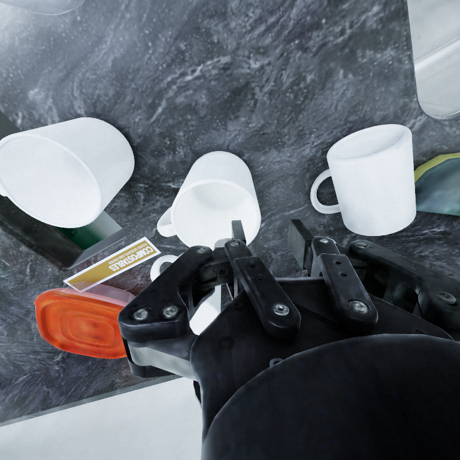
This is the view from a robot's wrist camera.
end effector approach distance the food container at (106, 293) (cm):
13.6
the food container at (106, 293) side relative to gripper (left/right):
left
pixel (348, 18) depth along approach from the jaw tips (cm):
8.1
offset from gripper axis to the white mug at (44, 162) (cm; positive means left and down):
+20.0, -4.2
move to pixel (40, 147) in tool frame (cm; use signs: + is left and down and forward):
+19.5, -5.5, +6.8
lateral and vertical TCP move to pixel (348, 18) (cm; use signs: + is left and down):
-7.4, -15.4
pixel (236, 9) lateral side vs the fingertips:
left
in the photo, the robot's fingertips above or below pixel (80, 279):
above
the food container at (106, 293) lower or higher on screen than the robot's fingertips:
lower
